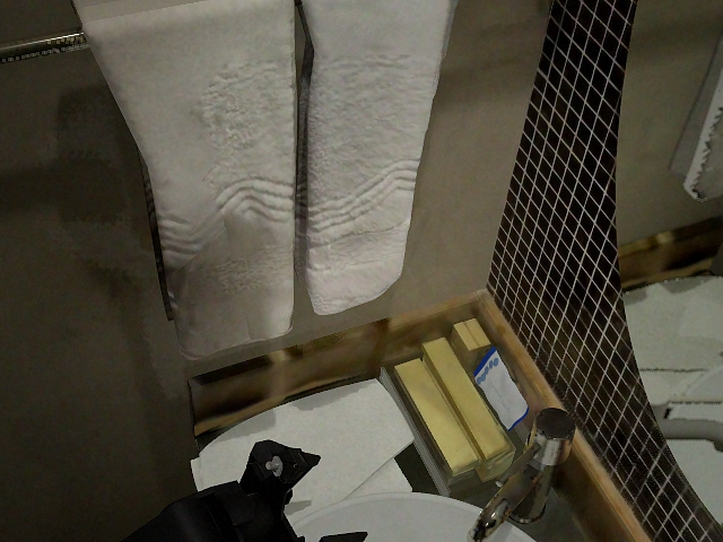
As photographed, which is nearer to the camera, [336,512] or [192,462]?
[336,512]

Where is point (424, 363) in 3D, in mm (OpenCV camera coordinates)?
(85, 125, 1330)

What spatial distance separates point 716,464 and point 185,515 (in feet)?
1.662

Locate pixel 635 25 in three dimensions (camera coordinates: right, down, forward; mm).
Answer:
(242, -217, 866)

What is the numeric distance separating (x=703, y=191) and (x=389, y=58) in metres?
0.293

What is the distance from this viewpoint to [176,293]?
0.905m

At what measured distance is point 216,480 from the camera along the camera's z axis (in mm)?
1211

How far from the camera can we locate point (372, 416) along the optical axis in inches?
50.73

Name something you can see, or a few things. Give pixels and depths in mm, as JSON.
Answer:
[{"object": "yellow amenity boxes", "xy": [416, 393], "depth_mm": 1286}, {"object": "chrome tap", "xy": [557, 434], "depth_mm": 1068}, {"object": "clear amenity tray", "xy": [467, 489], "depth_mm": 1209}, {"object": "large white bath towel", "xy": [226, 259], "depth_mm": 893}, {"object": "amenity box", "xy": [435, 349], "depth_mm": 1307}]

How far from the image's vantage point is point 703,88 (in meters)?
0.805

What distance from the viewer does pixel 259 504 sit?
97.0 cm

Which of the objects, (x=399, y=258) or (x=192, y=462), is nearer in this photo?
(x=399, y=258)

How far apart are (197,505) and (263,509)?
0.221 feet

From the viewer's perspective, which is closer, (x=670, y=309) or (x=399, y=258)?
(x=670, y=309)

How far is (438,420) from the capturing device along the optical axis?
49.65 inches

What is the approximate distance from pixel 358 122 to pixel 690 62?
0.927 ft

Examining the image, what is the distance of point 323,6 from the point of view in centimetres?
74.8

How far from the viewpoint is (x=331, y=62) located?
0.793 meters
